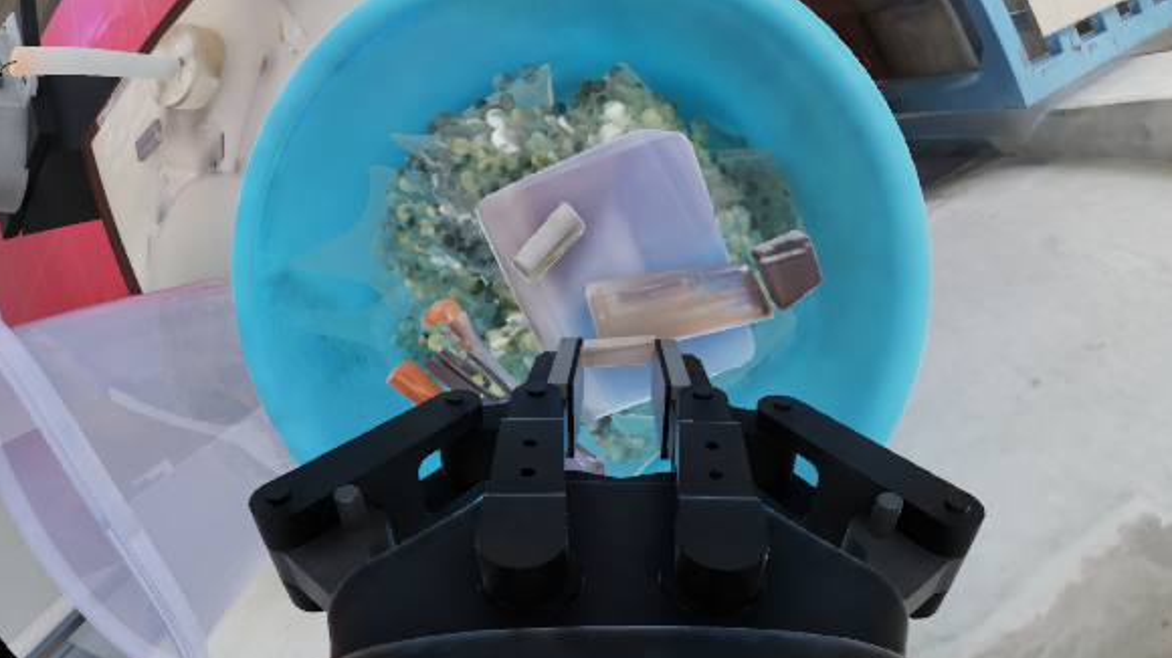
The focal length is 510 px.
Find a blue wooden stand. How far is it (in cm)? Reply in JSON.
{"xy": [1015, 81], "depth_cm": 32.5}
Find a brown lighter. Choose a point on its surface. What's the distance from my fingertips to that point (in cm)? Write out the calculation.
Where the fingertips would meet: pixel (617, 375), depth ≈ 15.5 cm
Brown lighter: pixel (613, 301), depth ≈ 16.1 cm
Ahead = object depth - fingertip depth = 16.1 - 15.5 = 0.6 cm
Right of the fingertips ≈ -0.1 cm
Down from the fingertips ≈ -2.3 cm
Straight-line distance = √(ahead² + right² + down²) = √(0.6² + (-0.1)² + (-2.3)²) = 2.4 cm
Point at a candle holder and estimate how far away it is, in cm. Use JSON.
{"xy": [184, 49], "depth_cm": 20.7}
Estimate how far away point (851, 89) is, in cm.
12.6
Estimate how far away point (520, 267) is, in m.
0.159
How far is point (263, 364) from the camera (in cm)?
16.3
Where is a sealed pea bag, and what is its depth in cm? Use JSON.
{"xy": [459, 154], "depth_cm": 18.5}
